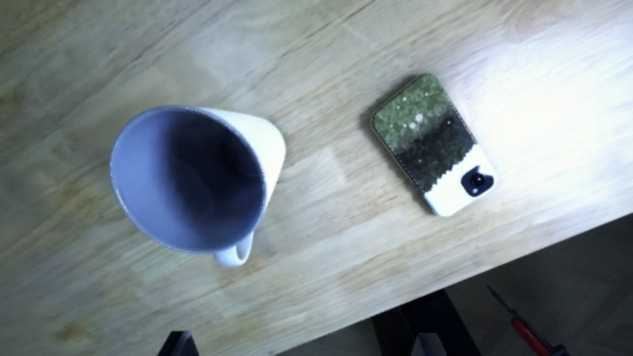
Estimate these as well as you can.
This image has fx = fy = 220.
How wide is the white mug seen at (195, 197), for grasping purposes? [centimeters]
8.4 centimeters.
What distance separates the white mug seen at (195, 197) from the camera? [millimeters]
169 millimeters.
